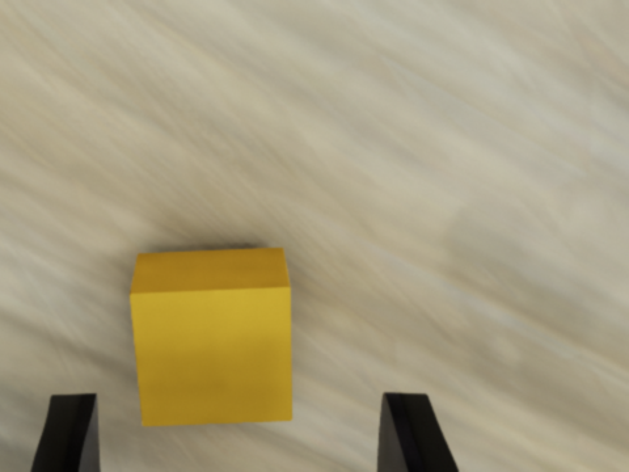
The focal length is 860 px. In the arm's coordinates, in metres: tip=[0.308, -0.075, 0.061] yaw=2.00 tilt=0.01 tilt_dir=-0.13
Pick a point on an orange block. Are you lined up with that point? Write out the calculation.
Orange block: pixel (233, 375)
Where the gripper would land: (235, 347)
Gap right in the picture ≈ 0.000 m
Gap up in the picture ≈ -0.007 m
Picture right, in the arm's axes = (cos(yaw), sin(yaw)) = (cos(2.00), sin(2.00)) = (-0.416, 0.909)
Picture up, in the arm's axes = (-sin(yaw), cos(yaw)) = (-0.909, -0.416)
Move = gap right × picture right + gap up × picture up = 0.000 × (-0.416, 0.909) + (-0.007) × (-0.909, -0.416) = (0.006, 0.003) m
Target = tip + move = (0.308, -0.075) + (0.006, 0.003) = (0.314, -0.072) m
Distance to move = √(0.006² + 0.003²) = 0.007 m
Lined up (within 0.02 m)? 0.007 < 0.02, so yes
